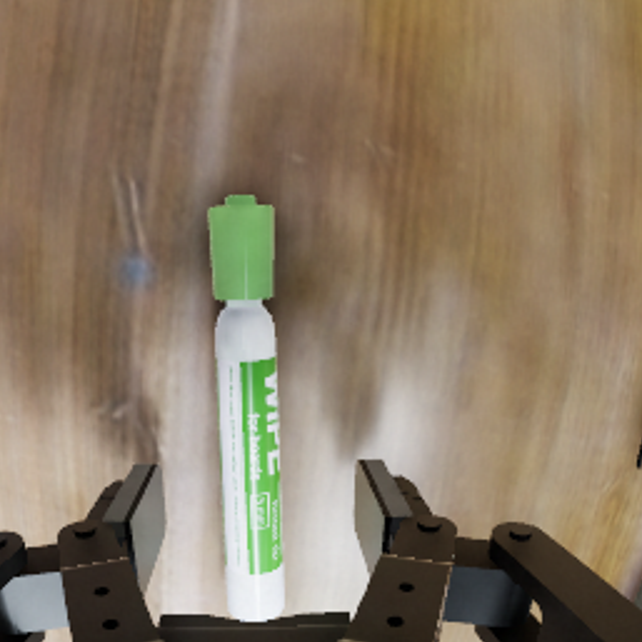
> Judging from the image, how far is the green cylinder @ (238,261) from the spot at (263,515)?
7.0 centimeters
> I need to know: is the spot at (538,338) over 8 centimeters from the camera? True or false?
true
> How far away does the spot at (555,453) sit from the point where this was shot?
17.7 centimeters
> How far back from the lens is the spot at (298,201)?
15.7 centimeters
